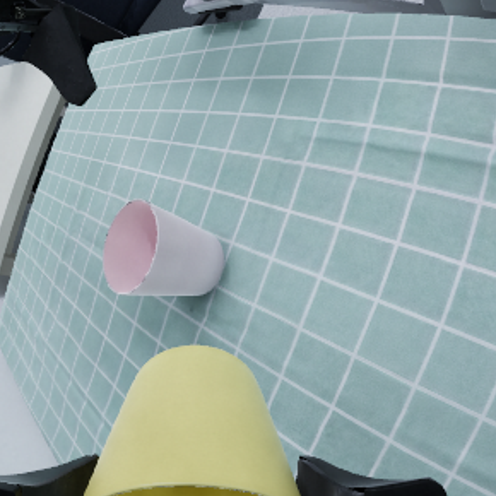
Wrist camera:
How far back from the lens is the pink cup located at <146, 253>? Use m. -> 0.374 meters
hmm, the pink cup located at <146, 253>... left of my hand or right? -> Left
